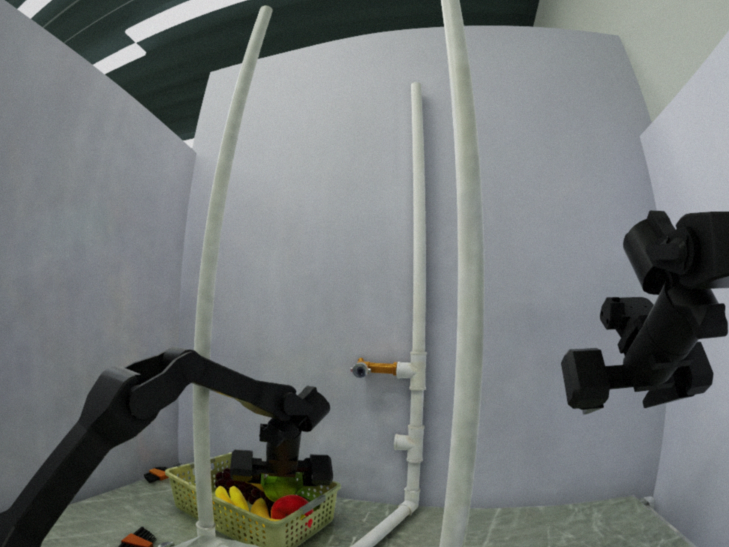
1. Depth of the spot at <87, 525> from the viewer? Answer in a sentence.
The depth is 39.8 centimetres.
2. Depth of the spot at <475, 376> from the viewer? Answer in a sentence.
The depth is 30.5 centimetres.
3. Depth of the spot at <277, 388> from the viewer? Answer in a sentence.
The depth is 51.6 centimetres.
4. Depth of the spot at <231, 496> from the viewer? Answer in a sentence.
The depth is 57.2 centimetres.
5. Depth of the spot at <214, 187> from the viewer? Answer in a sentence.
The depth is 51.1 centimetres.
